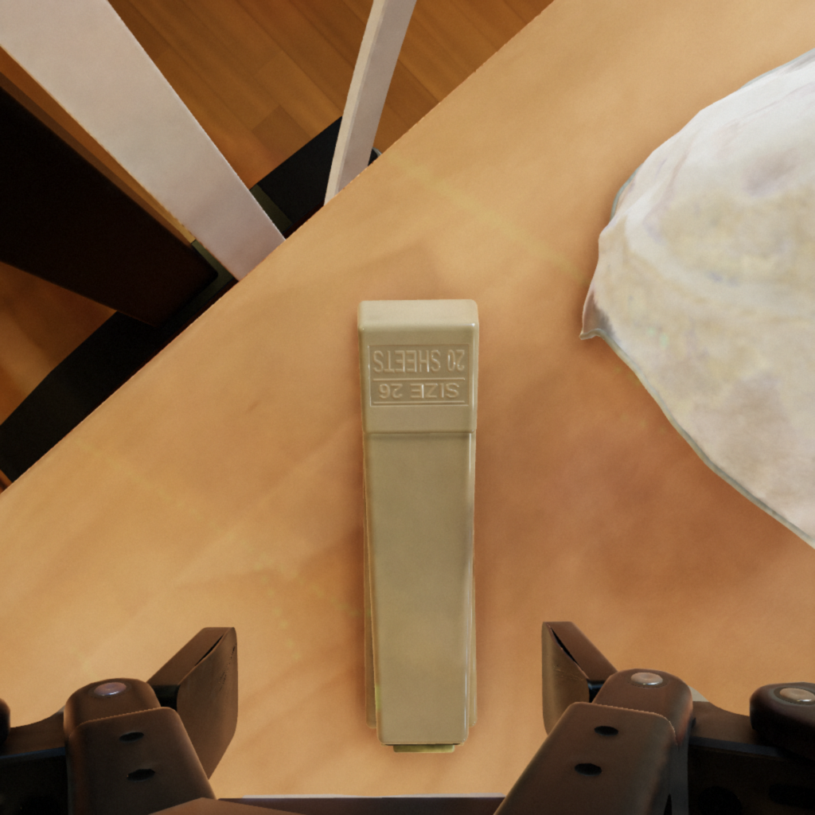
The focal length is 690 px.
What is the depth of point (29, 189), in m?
0.482
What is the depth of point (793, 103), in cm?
14.9
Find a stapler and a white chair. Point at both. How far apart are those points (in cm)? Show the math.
Stapler: pixel (427, 560), depth: about 18.8 cm
White chair: pixel (165, 161), depth: about 25.8 cm
Gap in the image plane: about 16.4 cm
Depth gap = 25.8 - 18.8 = 7.0 cm
Total distance = sqrt(gap in the image plane^2 + depth gap^2) = sqrt(16.4^2 + 7.0^2) = 17.8 cm
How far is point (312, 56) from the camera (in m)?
1.004
